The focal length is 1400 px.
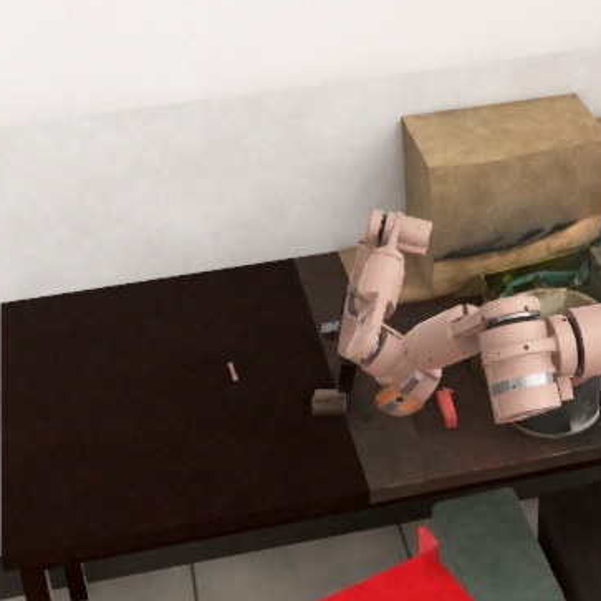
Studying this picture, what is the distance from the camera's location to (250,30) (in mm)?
2691

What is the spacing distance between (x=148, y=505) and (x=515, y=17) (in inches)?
47.42

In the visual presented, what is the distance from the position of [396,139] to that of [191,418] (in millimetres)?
739

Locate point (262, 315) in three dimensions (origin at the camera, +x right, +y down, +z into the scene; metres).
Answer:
(-0.076, 0.029, 2.832)

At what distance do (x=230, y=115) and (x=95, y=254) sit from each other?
41.3 cm

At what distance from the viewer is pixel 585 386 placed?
7.936ft

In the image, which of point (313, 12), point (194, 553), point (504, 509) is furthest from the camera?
point (194, 553)

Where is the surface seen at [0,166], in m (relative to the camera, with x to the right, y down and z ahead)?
(-0.585, -0.263, 2.759)

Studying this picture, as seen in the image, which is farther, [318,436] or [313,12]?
[313,12]

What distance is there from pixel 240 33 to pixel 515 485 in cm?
141.7

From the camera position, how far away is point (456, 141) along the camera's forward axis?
2.751 metres

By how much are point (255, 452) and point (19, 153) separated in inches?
30.38

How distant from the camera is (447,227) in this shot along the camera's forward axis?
2.733 m

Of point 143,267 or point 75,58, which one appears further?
point 143,267

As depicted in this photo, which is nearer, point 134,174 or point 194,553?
point 134,174

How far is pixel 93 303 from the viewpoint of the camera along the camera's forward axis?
114.41 inches

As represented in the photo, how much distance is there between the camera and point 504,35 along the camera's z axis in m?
2.793

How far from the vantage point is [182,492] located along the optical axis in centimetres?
242.3

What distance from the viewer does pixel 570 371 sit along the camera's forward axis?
1.842m

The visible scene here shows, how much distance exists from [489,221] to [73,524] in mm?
979

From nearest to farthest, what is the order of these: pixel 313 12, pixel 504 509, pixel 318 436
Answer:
pixel 318 436
pixel 313 12
pixel 504 509

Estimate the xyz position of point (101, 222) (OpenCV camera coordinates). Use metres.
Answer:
(-0.404, -0.159, 2.870)

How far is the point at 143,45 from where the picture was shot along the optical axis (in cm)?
267.0
